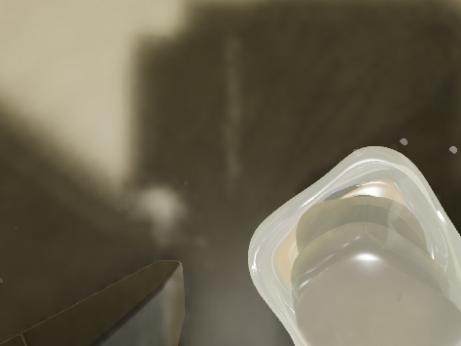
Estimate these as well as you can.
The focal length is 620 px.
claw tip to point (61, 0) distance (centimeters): 8.5
